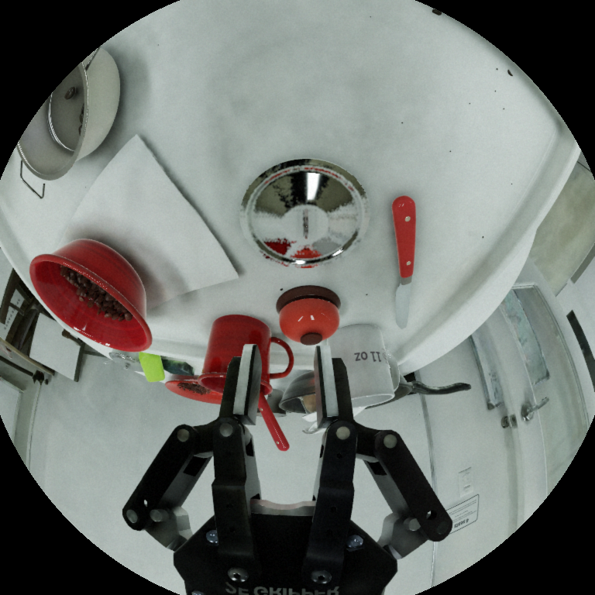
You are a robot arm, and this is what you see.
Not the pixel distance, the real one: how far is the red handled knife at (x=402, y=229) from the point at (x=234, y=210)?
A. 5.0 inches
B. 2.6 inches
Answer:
A.
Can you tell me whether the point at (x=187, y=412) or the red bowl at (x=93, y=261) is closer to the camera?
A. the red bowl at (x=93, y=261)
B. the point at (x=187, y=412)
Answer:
A.
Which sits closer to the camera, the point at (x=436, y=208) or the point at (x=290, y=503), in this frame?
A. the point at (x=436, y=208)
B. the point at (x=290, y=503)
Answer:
A.
